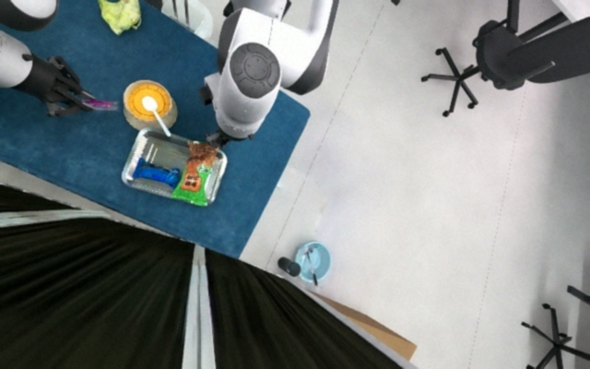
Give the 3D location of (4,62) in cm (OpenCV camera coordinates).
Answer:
(-46.3, -19.4, 39.4)

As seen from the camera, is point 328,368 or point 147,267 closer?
point 328,368

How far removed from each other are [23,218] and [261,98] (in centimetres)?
80.3

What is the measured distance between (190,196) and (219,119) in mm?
352

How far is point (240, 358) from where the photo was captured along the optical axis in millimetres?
346

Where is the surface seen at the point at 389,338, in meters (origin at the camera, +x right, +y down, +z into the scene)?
(0.482, 0.783, 1.261)

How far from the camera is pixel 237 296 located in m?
0.622

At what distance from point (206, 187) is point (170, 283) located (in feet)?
0.966

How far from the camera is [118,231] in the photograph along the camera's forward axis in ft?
3.098

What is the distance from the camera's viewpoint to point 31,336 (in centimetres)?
27.6

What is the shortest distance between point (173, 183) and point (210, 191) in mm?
106

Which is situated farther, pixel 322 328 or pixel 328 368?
pixel 322 328

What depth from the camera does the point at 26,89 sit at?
451 mm

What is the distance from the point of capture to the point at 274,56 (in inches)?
13.38

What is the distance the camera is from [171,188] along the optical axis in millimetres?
729

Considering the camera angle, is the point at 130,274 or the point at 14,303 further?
the point at 130,274

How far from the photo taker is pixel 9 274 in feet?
1.285
